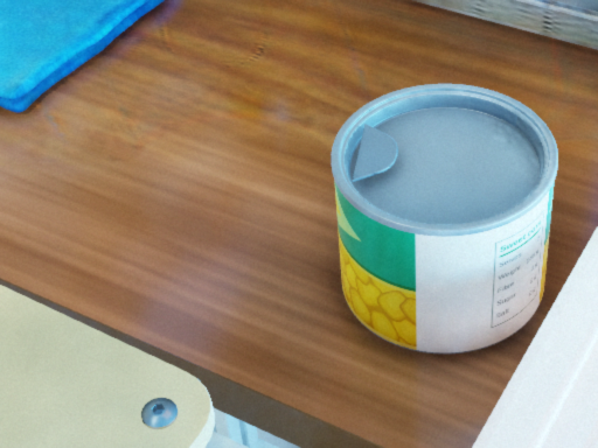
How long would a straight line from the point at (162, 126) to the round can located at (505, 285) be? Tell me briefly.

approx 6.4 in

What is the depth value of the round can located at (505, 285)? Tell me briefly.

The depth is 14.1 in.

If I'm looking through this camera, how far away is the point at (147, 201)? Tell me briefly.

Somewhere near 17.1 in.

